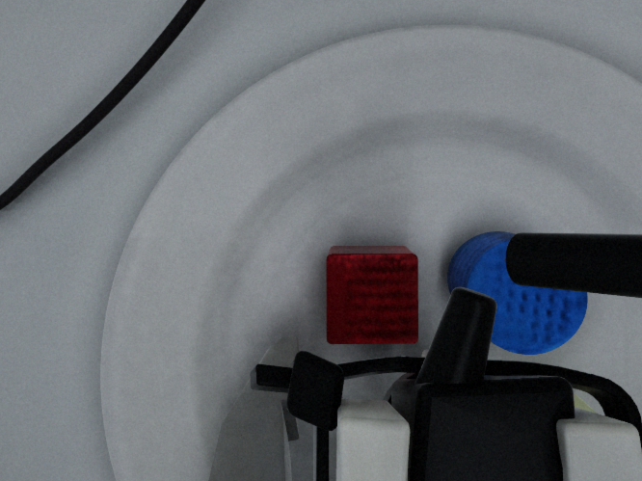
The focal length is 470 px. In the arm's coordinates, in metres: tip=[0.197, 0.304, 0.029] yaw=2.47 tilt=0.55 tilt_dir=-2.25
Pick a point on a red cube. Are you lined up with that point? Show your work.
Red cube: pixel (355, 283)
Spot straight below the gripper: (358, 327)
Error right in the picture ≈ -0.001 m
Error up in the picture ≈ 0.016 m
Picture right, in the arm's axes = (cos(yaw), sin(yaw)) = (cos(2.47), sin(2.47)) = (-0.783, 0.622)
Picture up, in the arm's axes = (-sin(yaw), cos(yaw)) = (-0.622, -0.783)
Move = error right · picture right + error up · picture up = -0.001 · (-0.783, 0.622) + 0.016 · (-0.622, -0.783) = (-0.009, -0.013) m
Goal = tip + move = (0.197, 0.304) + (-0.009, -0.013) = (0.188, 0.291) m
Distance to move = √((-0.009)² + (-0.013)²) = 0.016 m
Lined up (within 0.02 m)? 0.016 < 0.02, so yes
